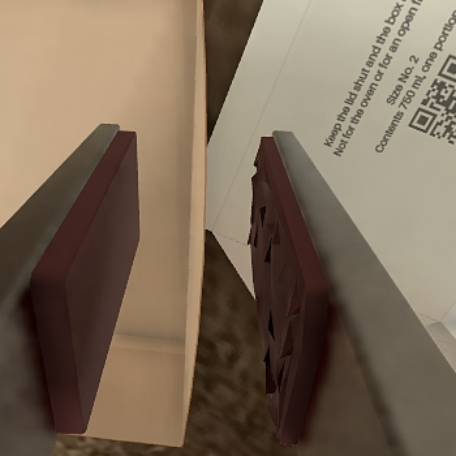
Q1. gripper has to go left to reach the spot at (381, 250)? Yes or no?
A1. No

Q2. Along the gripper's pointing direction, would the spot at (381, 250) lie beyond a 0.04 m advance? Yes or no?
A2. Yes

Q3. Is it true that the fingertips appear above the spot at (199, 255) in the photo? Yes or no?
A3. Yes

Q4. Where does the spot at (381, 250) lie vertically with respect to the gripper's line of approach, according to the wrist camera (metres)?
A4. 0.067 m down

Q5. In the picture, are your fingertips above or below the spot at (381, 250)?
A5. Above

